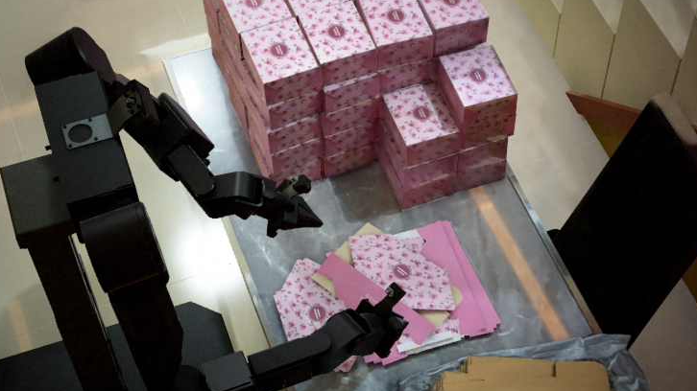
Depth of the grey plastic bag at (634,383) from the viewer?
A. 29 feet
B. 8 feet
C. 19 feet
D. 12 feet
B
Which is more close to camera, pixel (496,211) or pixel (159,221)?
A. pixel (159,221)
B. pixel (496,211)
B
Estimate how far the pink box at (252,11) lies from the grey plastic bag at (634,383) in the physical scene.
A. 3 feet
B. 2 feet
C. 1 foot
A
Give the depth of pixel (410,127) relative to the camera.
A. 6 feet
B. 8 feet
B
